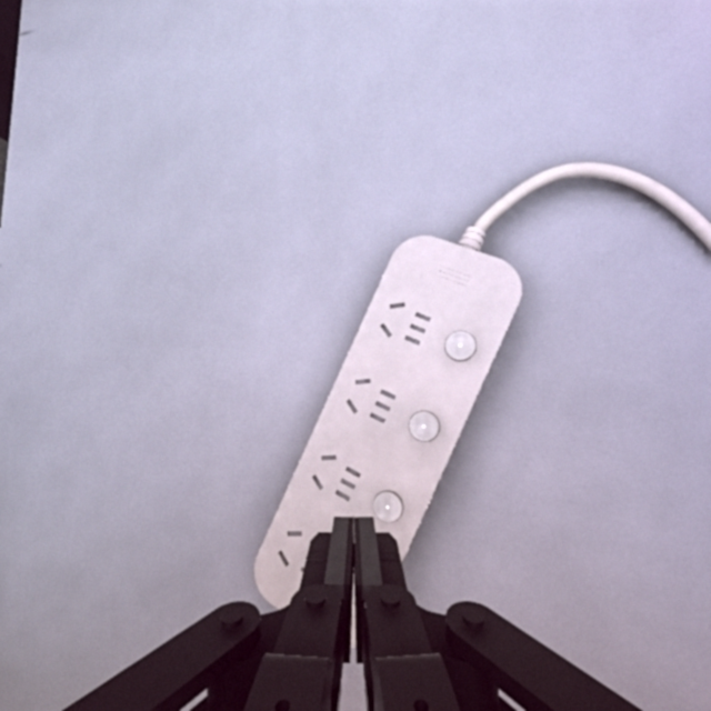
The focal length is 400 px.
What's the depth of the white power cord seen at column 516, row 197 in this frame, in inches? Tell me briefly. Maybe 8.3 inches.
What distance separates the white power cord seen at column 516, row 197 from the white power strip seen at column 418, row 343, in inches? Tell me briefly. Estimated: 3.7 inches.
Distance of the spot at column 38, row 320 relative to the spot at column 390, row 680, in inches? Answer in a sentence. They're about 13.6 inches apart.
Camera distance of the spot at column 536, row 6, in inches? Tell me briefly. Depth: 9.3 inches.
Not the pixel distance, the real one: how far is the spot at column 536, row 6 from the spot at column 441, row 709, in inches? Tell me briefly. Somewhere around 12.8 inches.
please estimate depth for the spot at column 667, row 182
Give it in inches. Tell me briefly. Looks like 8.3 inches.
